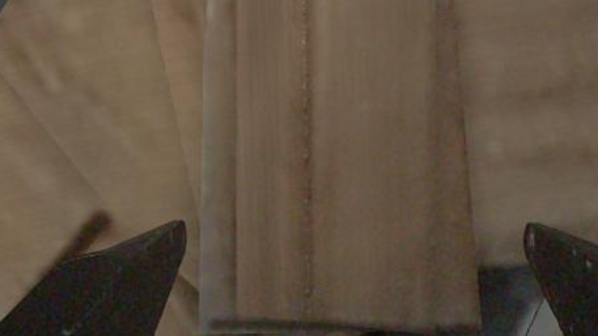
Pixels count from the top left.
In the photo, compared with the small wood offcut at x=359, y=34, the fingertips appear lower.
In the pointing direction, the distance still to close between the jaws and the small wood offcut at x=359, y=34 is 6.2 cm.
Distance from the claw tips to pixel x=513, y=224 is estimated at 7.4 cm.
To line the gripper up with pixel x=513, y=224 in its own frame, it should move 5.4 cm right and 1.9 cm down.
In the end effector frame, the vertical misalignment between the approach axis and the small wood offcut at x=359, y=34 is 3.9 cm up.
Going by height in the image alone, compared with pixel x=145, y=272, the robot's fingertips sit higher.
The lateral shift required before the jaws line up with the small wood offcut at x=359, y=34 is 0.3 cm right.
